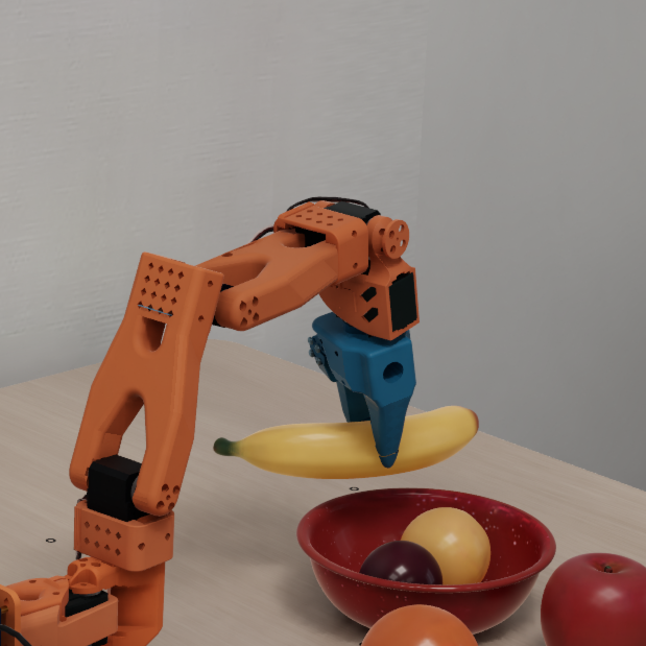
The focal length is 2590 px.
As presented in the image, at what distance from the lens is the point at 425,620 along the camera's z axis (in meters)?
1.469

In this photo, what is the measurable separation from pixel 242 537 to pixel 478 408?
0.804m

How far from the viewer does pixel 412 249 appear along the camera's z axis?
2.404 m

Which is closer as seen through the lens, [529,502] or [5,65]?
[529,502]

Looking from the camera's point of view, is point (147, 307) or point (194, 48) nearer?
point (147, 307)

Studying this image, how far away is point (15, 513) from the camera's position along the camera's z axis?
1.782 m

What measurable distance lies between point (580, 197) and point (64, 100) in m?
0.692

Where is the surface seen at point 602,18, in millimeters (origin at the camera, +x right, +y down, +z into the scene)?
(273, -297, 2521)

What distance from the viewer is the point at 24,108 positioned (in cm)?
202.7

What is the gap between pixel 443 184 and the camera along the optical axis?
2.411 meters

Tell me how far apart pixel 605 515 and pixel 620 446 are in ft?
2.960

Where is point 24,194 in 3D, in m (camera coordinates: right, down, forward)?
(-0.236, -0.102, 2.049)

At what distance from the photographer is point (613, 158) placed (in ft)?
8.495

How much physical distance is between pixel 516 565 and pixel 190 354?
0.327 metres

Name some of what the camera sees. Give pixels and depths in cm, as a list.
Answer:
- yellow banana [429, 428]: 167.1 cm
- red apple [596, 614]: 152.9 cm
- orange fruit [429, 645]: 145.8 cm

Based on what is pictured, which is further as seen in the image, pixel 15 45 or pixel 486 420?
pixel 486 420

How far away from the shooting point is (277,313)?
1491mm

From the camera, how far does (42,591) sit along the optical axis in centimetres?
144.3
